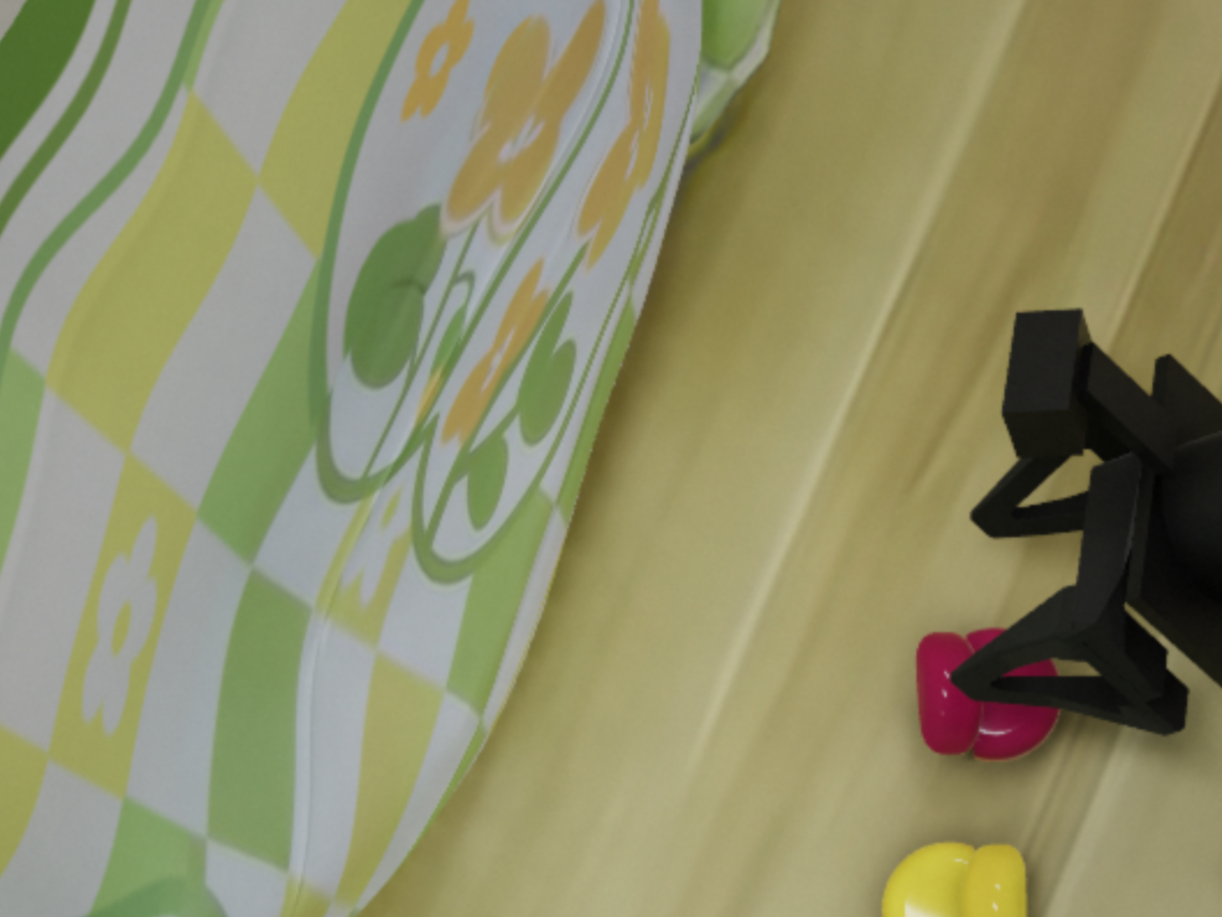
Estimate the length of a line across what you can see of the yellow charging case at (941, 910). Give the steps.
Physical size: about 5.4 cm
Edges: (881, 910), (1024, 910)
Apparent size = 1024 - 881 = 143 px
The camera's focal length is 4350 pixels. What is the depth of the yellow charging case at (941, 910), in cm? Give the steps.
Distance = focal length * physical size / apparent size = 4350 * 5.4 / 143 = 164.3 cm
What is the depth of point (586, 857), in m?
1.630
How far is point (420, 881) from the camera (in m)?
1.635
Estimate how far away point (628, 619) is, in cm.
164.5
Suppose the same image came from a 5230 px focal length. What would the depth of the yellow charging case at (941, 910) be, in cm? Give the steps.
Distance = focal length * physical size / apparent size = 5230 * 5.4 / 143 = 197.5 cm
